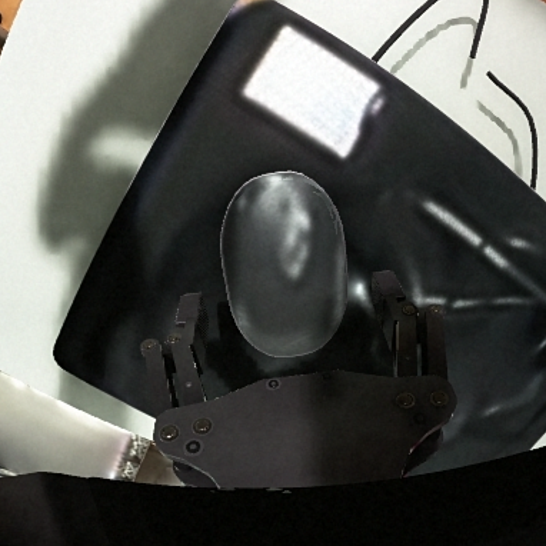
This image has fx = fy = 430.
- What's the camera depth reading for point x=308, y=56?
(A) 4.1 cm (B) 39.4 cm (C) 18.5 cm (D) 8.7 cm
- C
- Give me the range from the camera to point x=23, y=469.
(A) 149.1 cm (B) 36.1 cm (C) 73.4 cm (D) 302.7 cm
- C
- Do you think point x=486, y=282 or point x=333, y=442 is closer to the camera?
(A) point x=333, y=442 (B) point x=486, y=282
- A
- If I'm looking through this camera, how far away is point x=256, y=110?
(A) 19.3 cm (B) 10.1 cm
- A
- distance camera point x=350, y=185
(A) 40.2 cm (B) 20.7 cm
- B
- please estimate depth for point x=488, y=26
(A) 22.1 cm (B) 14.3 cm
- A
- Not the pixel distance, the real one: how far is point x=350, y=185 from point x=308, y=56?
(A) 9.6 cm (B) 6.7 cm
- B
